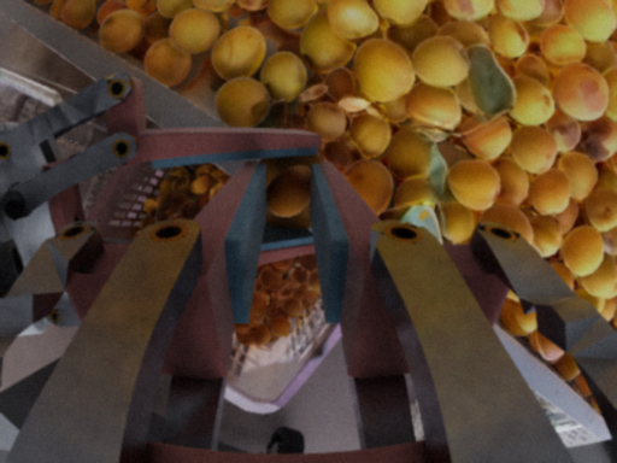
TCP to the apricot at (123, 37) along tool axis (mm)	113
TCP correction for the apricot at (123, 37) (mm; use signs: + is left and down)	[122, -90]
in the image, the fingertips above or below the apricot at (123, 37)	below
